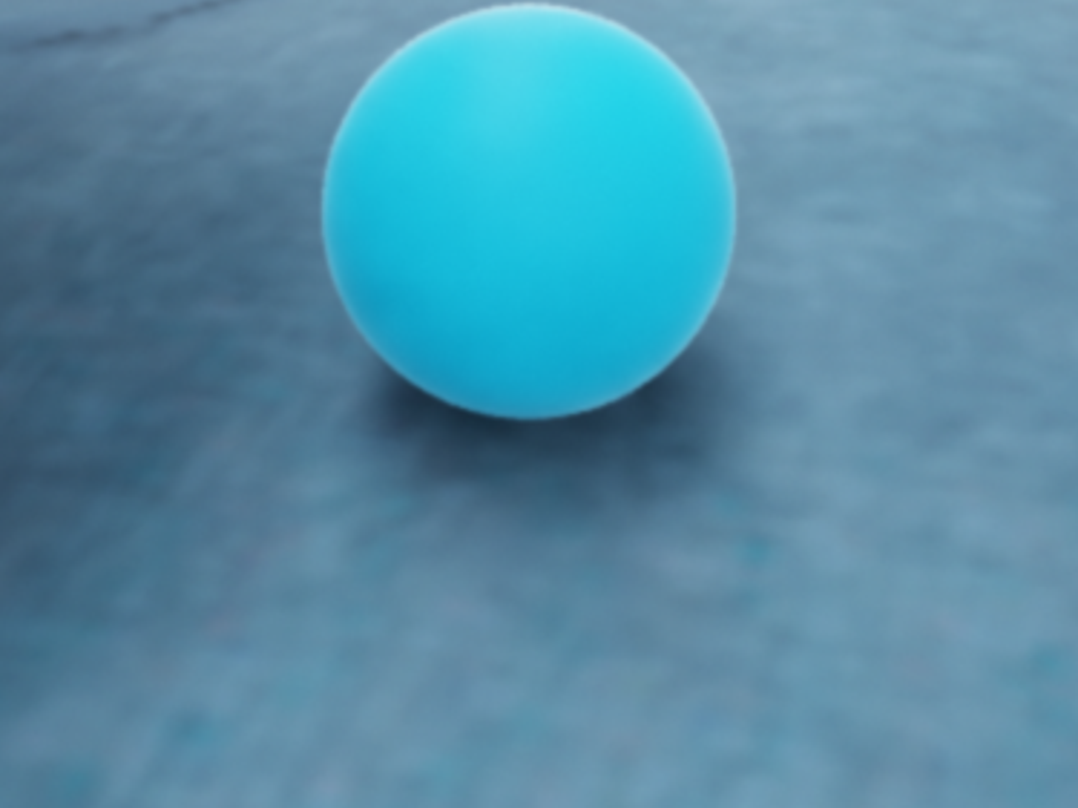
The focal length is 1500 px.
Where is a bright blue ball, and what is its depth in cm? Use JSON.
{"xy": [556, 248], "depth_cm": 20.1}
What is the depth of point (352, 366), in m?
0.25
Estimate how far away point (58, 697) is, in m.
0.19
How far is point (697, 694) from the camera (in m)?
0.19
